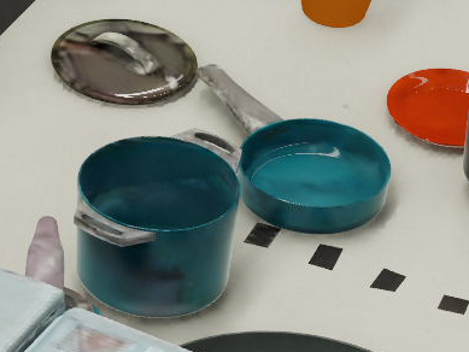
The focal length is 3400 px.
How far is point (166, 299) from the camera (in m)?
2.342
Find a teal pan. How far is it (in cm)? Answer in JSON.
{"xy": [350, 179], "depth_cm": 250.9}
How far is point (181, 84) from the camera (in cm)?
257.9
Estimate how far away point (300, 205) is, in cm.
243.6
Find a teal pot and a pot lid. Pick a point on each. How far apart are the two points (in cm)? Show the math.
Teal pot: pixel (166, 240), depth ≈ 230.9 cm
Pot lid: pixel (113, 64), depth ≈ 258.5 cm
Difference across the image ≈ 14.4 cm
Depth difference = 258.5 - 230.9 = 27.6 cm
Total distance = √(difference across the image² + depth difference²) = √(14.4² + 27.6²) = 31.1 cm
